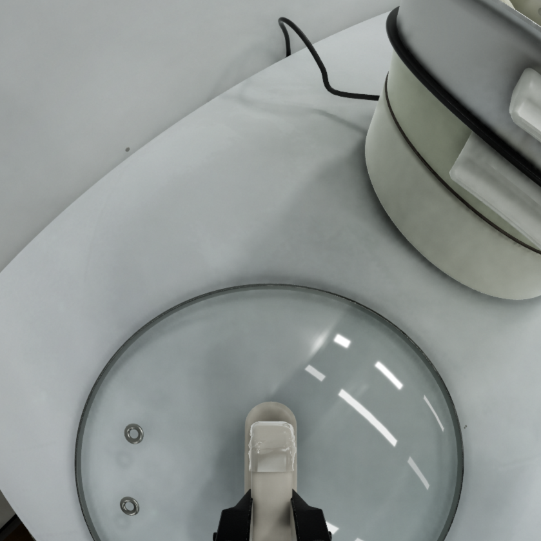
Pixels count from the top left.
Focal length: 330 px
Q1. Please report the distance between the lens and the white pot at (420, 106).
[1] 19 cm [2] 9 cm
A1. 1

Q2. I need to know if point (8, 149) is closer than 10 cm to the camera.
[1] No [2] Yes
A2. 1

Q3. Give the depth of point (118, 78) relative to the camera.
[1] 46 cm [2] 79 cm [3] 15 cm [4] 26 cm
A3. 4

